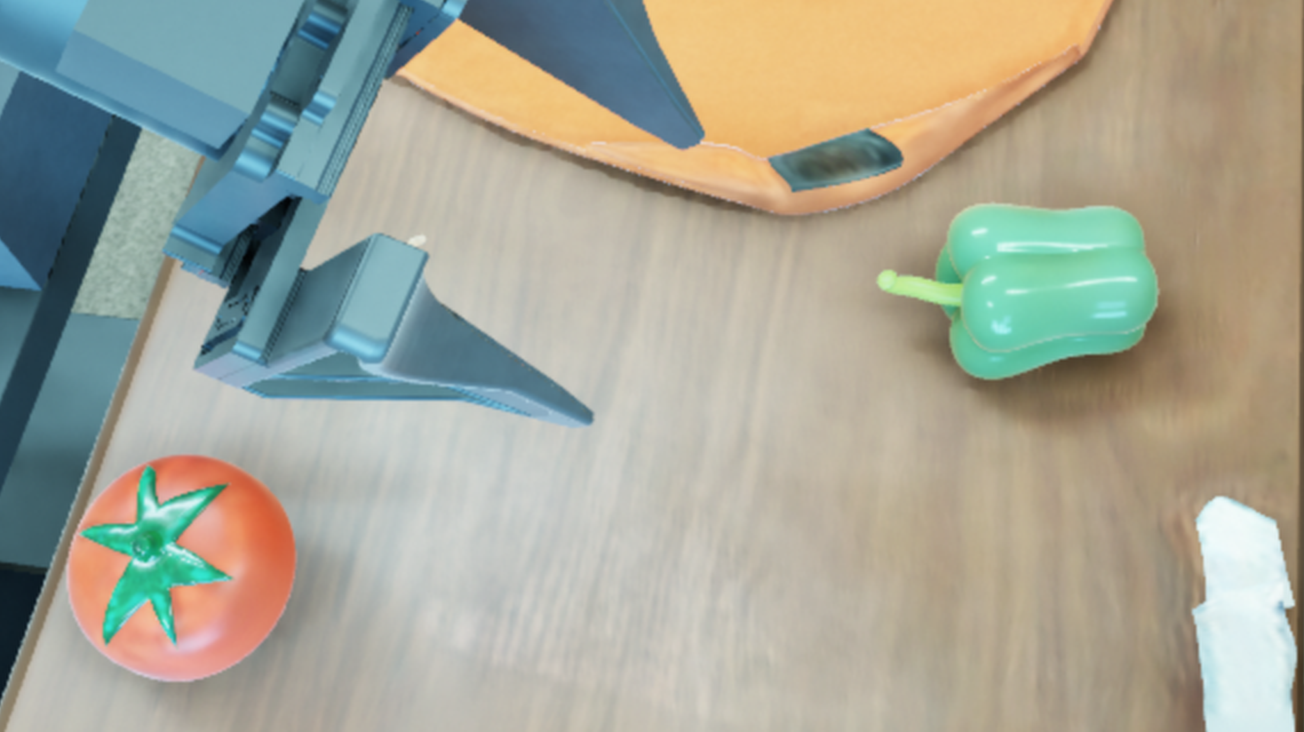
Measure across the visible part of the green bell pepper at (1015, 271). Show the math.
Actual span ≈ 4.8 cm
Opposite edges: (1000, 203), (1037, 368)
Span in the image = √((1037 - 1000)² + (368 - 203)²) = 169 px
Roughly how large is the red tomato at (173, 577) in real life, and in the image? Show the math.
Actual span ≈ 5.7 cm
Opposite edges: (117, 662), (245, 471)
Span in the image = √((245 - 117)² + (662 - 471)²) = 230 px
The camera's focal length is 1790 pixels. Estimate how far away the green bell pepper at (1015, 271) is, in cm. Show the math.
Distance from the camera = focal length · actual span / span in the image = 1790 · 4.8 / 169 = 50.8 cm
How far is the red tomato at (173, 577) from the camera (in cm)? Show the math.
Distance from the camera = focal length · actual span / span in the image = 1790 · 5.7 / 230 = 44.4 cm
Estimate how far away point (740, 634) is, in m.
0.485
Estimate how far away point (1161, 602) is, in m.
0.483
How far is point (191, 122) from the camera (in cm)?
26.0
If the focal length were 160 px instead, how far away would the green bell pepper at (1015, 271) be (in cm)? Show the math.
Distance from the camera = focal length · actual span / span in the image = 160 · 4.8 / 169 = 4.5 cm
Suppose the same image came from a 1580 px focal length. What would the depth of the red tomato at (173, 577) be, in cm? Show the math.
Distance from the camera = focal length · actual span / span in the image = 1580 · 5.7 / 230 = 39.2 cm
